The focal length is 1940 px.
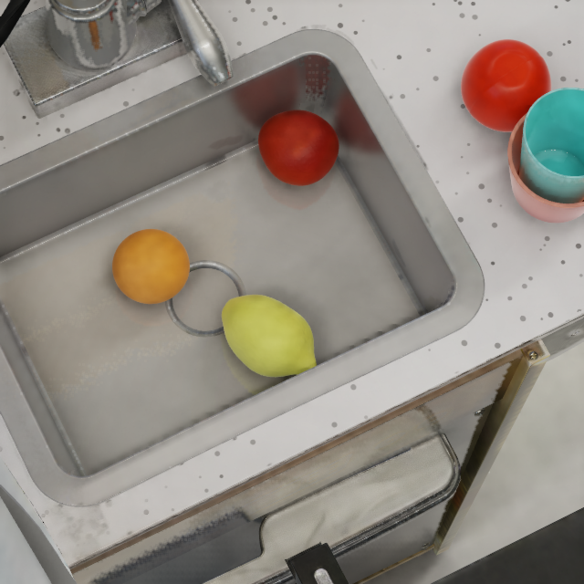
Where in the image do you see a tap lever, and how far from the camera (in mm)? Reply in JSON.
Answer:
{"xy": [194, 31], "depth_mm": 1003}

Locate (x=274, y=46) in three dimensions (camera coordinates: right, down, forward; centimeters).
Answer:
(-1.0, -13.2, 104.1)

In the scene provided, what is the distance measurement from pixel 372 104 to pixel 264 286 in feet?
0.392

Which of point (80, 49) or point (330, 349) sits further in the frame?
point (330, 349)

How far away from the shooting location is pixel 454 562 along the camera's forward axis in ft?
4.985

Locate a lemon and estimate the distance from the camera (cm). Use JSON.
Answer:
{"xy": [270, 338], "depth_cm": 101.8}

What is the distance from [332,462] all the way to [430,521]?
382 mm

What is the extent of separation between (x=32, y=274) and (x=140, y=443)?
0.114m

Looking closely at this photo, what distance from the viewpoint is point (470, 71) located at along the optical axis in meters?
1.008

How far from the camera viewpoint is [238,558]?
3.840 ft

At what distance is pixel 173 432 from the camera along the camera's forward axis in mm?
1042

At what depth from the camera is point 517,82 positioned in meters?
0.995

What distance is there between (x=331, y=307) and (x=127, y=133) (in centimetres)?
14.9

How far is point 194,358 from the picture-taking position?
1.055 metres

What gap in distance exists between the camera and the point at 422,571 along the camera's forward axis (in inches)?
59.72

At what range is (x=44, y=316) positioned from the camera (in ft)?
3.484

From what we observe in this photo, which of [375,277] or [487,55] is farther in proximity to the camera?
[375,277]

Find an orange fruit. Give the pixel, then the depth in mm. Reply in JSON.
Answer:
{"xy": [163, 269], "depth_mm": 1031}

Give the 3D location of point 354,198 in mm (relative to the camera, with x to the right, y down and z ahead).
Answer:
(35, -52, 1086)

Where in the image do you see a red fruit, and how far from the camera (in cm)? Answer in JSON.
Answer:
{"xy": [314, 142], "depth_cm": 105.7}

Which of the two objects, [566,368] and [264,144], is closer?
[264,144]
